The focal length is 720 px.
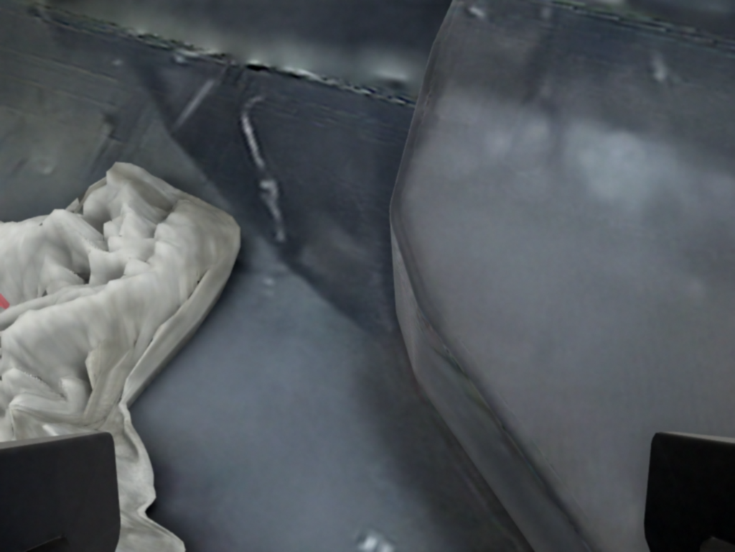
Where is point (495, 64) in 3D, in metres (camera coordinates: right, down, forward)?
(0.028, -0.046, 0.158)

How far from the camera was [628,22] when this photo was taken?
0.161 metres

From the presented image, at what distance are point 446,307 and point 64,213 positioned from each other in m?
0.104

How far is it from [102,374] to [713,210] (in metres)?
0.146

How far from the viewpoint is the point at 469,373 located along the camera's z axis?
133 millimetres

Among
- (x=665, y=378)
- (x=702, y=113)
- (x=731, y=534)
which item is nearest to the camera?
(x=731, y=534)

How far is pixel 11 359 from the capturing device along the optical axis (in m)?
0.175

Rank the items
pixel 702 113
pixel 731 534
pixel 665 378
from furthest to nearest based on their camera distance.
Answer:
pixel 702 113
pixel 665 378
pixel 731 534

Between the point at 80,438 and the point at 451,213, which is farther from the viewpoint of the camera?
the point at 451,213

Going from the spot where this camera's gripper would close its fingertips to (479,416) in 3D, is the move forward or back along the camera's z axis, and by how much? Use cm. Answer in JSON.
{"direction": "forward", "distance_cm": 5.3}

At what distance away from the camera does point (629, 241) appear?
14.1 centimetres

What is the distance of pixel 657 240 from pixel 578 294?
20 mm

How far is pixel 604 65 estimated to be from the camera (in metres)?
0.157

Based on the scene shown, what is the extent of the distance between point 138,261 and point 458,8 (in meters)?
0.101

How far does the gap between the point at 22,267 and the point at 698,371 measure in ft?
0.523

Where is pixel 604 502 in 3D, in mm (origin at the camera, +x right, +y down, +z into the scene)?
(40, 38, 123)

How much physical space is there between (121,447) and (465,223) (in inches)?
4.30

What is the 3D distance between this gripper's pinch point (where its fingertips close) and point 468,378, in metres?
0.047

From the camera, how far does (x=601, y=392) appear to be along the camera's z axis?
0.426 feet

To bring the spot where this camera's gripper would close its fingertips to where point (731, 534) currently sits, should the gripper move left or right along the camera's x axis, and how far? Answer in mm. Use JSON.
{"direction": "right", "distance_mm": 34}

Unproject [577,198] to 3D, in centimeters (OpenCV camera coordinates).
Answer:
(4.2, -1.6, 14.5)

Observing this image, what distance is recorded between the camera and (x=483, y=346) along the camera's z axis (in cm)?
13.4

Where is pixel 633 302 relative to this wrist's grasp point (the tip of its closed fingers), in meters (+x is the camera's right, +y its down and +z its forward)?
(0.048, -0.021, 0.045)

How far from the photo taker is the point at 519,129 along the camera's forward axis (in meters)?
0.151

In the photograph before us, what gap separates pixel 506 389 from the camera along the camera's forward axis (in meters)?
0.131

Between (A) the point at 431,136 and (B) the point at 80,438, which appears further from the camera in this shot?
(A) the point at 431,136
